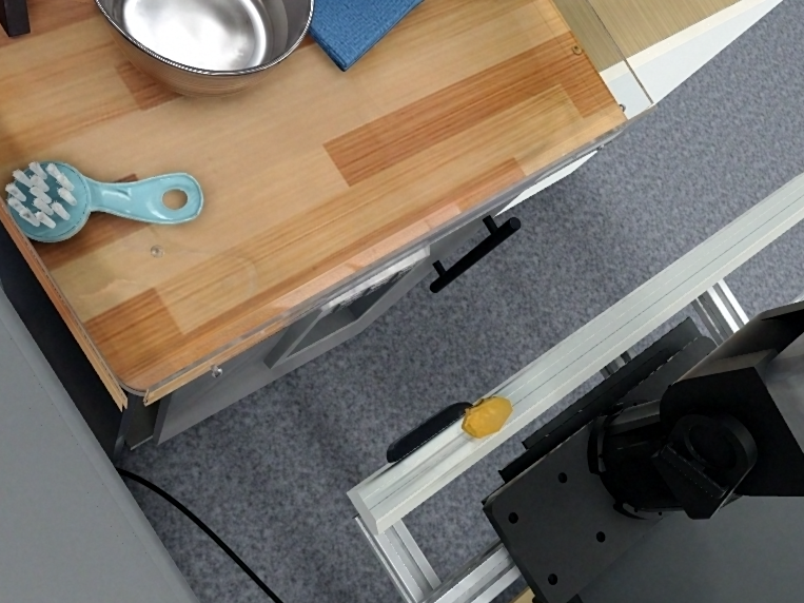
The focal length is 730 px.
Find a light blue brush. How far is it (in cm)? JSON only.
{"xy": [42, 210], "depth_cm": 35.2}
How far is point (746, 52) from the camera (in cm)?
146.3
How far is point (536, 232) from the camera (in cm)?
120.8
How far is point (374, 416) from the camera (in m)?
1.050
